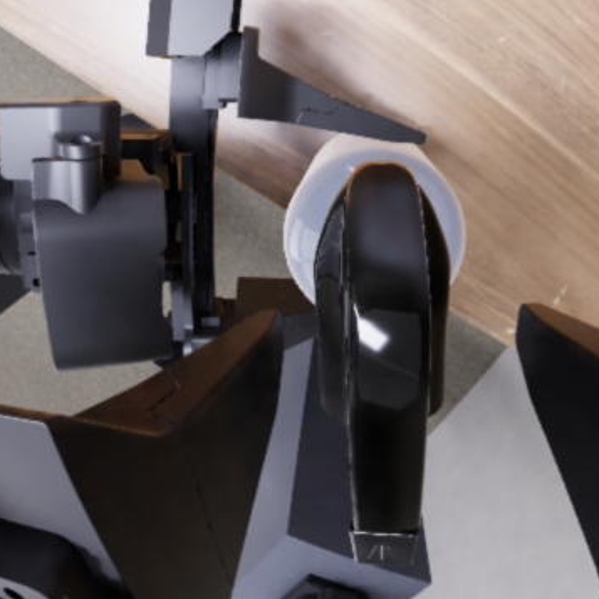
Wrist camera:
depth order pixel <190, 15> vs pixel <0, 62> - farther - pixel <0, 62>
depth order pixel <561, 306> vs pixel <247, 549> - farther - pixel <247, 549>
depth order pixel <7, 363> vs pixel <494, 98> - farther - pixel <7, 363>
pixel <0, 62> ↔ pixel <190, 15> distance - 131.0 centimeters
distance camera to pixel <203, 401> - 6.7 centimeters
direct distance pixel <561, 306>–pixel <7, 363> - 163.1 centimeters
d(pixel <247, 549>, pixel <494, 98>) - 42.7 centimeters
